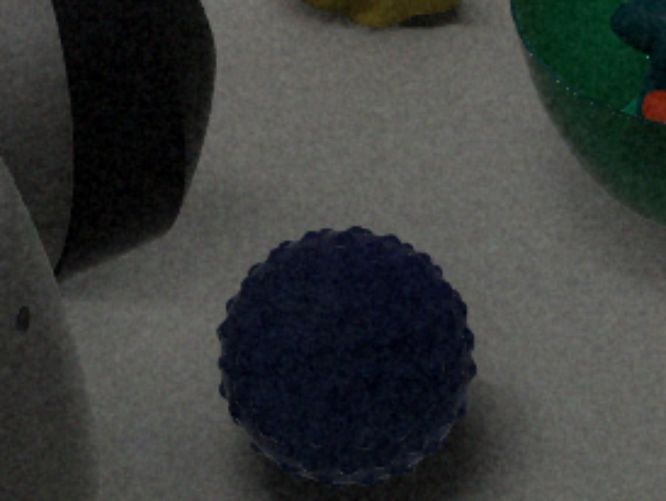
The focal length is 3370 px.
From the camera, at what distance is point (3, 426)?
62.8 centimetres

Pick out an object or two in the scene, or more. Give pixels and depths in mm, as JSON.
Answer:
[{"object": "dark blue ball", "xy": [312, 363], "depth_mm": 1072}]

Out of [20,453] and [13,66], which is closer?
[20,453]

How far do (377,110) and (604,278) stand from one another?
12.4 centimetres

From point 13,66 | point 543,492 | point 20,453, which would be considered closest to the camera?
point 20,453

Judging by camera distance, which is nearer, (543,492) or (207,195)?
(543,492)

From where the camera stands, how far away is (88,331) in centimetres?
119.0

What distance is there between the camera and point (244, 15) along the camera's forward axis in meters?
1.31

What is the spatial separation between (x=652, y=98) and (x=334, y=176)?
0.13 metres

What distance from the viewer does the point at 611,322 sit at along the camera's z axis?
1173mm

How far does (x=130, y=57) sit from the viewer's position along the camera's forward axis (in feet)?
2.36

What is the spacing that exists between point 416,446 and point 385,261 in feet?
0.20

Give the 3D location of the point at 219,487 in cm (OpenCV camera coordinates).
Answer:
(-3.8, 8.0, 113.2)

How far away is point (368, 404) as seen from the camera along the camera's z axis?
107.4 centimetres

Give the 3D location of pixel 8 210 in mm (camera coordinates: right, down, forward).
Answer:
(-61, -8, 627)

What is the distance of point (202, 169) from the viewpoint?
1.25 meters

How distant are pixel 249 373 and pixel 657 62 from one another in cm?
20.4

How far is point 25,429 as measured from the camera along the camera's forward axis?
634 millimetres
